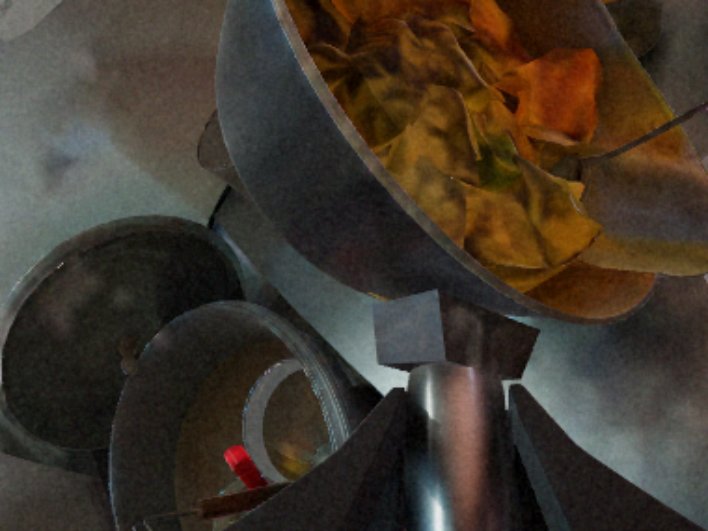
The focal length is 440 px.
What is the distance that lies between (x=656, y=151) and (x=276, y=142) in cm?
23.2

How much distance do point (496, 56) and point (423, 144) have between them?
101 mm

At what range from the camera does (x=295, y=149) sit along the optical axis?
9.4 centimetres

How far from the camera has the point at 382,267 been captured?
113mm

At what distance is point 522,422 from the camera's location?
7.7cm

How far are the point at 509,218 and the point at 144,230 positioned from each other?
46.5 centimetres

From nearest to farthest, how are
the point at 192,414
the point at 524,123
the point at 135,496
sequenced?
the point at 524,123 < the point at 135,496 < the point at 192,414

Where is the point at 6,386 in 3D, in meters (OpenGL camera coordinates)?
(-0.472, -0.174, -0.461)

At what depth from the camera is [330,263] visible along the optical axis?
0.451 ft

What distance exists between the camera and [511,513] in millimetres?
83

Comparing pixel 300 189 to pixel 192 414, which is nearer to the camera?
pixel 300 189

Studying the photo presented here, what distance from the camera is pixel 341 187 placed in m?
0.089

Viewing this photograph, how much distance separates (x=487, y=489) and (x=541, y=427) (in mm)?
21

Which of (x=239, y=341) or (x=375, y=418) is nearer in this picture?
(x=375, y=418)

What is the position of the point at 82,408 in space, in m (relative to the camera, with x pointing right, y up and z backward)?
(-0.432, -0.231, -0.592)

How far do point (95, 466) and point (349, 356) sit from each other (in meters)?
0.570

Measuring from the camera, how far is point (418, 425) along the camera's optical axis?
0.311 ft

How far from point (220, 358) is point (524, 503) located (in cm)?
63.5

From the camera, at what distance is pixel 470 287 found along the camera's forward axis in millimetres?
95

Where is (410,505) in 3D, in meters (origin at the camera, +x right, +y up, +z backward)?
(0.010, -0.054, -0.089)

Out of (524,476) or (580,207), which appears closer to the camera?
(524,476)

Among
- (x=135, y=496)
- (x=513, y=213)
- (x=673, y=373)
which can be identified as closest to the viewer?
(x=513, y=213)

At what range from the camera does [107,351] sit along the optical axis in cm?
58.3
